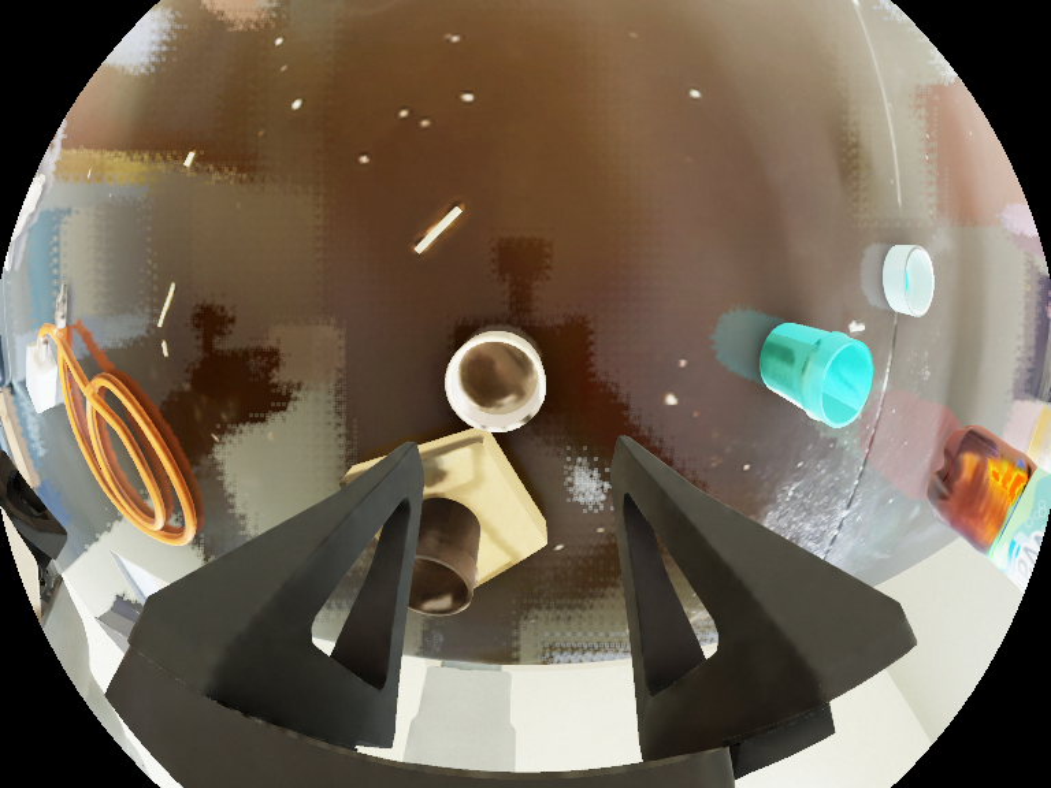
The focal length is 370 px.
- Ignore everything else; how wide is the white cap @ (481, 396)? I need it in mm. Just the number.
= 36
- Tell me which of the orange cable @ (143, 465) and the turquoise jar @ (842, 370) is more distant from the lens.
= orange cable
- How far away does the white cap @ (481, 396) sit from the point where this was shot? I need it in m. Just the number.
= 0.141
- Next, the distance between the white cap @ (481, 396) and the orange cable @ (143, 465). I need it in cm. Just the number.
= 24.8
